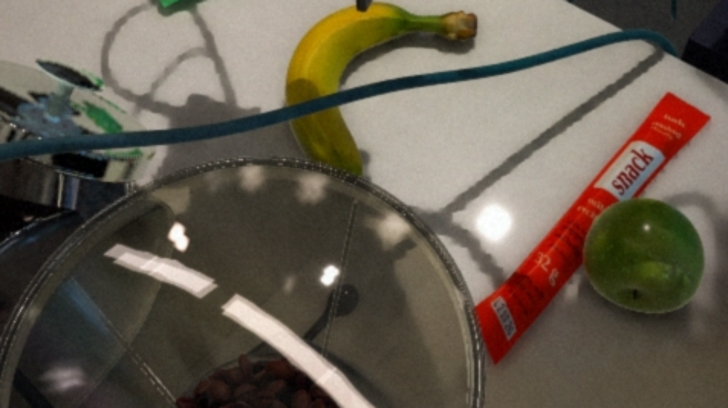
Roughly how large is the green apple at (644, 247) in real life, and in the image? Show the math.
Actual size ≈ 7.1 cm
Endpoints: (635, 309), (653, 198)
Size in pixels = √((653 - 635)² + (309 - 198)²) = 112 px
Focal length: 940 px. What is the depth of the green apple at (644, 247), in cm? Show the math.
Depth = focal length · actual size / size in pixels = 940 · 7.1 / 112 = 59.6 cm
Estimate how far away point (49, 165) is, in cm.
49.4
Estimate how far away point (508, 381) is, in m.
0.59
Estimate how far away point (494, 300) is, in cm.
61.0
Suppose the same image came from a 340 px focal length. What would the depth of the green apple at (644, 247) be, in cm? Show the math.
Depth = focal length · actual size / size in pixels = 340 · 7.1 / 112 = 21.6 cm
